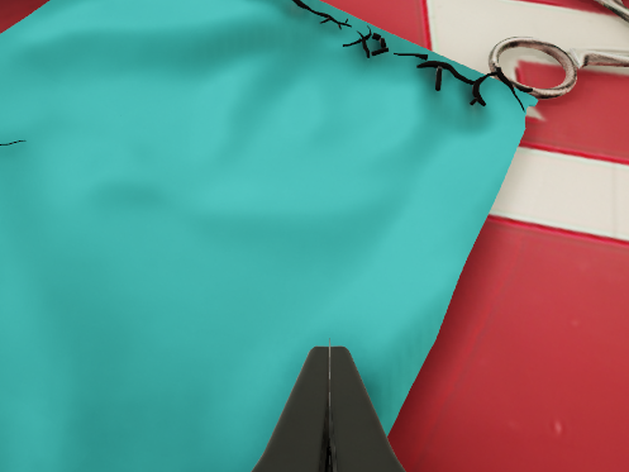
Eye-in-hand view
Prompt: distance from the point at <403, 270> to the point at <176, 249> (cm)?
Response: 5.1

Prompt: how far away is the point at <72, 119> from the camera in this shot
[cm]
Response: 14.7

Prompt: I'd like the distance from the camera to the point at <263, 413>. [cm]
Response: 11.5

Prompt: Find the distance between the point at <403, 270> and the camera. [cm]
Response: 12.7

